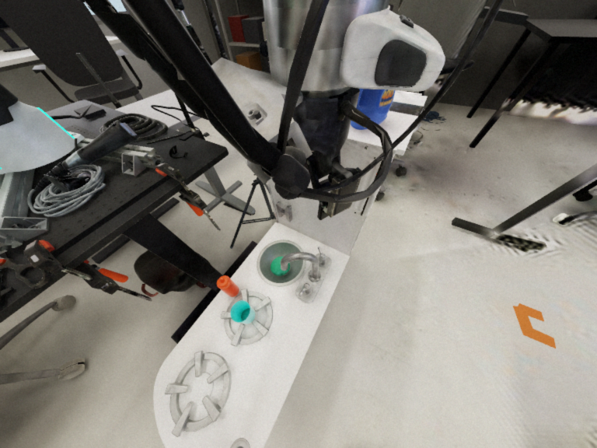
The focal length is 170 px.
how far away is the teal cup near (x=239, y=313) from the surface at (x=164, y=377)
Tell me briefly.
Approximately 21.4 centimeters.
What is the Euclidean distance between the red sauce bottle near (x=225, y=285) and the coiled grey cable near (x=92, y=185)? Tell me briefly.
Just about 38.7 centimeters.
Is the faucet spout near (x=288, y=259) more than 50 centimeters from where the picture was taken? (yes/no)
no
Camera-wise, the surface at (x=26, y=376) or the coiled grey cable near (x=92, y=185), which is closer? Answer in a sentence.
The closer one is the coiled grey cable near (x=92, y=185).
